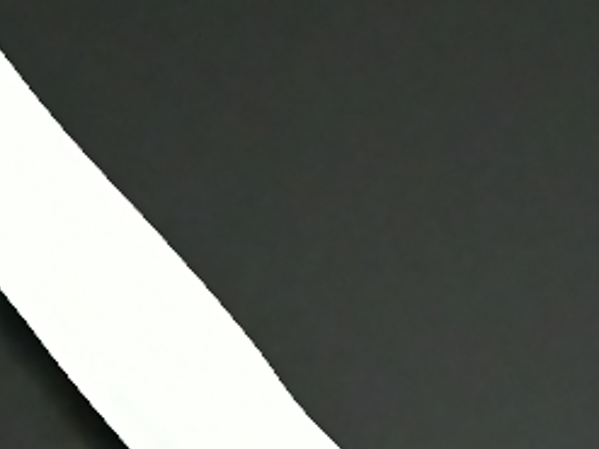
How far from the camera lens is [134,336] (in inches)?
25.90

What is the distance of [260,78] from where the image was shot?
69.3cm

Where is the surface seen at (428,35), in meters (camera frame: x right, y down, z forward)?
(0.016, -0.023, 0.697)

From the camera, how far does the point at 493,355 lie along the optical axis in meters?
0.662

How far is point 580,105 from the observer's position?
0.688 metres

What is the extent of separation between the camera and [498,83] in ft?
2.266

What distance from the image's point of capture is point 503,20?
69.8 centimetres

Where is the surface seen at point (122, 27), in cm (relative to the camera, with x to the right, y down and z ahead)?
(-2.2, -2.4, 69.9)

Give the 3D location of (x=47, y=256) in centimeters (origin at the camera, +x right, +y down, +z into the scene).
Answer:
(-2.9, 0.4, 66.5)

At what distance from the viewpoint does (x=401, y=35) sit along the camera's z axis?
27.43 inches

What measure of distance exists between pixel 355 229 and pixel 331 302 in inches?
0.46

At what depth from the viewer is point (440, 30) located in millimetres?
697

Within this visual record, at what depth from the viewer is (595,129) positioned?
2.248ft
